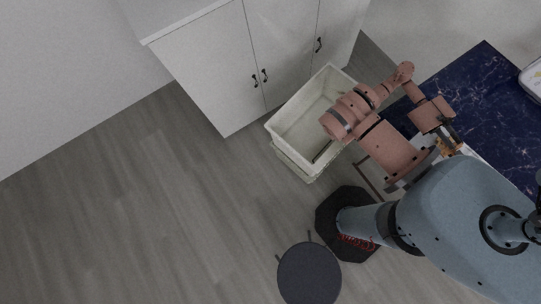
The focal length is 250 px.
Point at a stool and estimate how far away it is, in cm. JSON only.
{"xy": [321, 273], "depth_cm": 124.5}
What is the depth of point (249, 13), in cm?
104.6
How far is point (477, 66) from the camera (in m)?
1.242
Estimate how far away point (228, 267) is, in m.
1.688
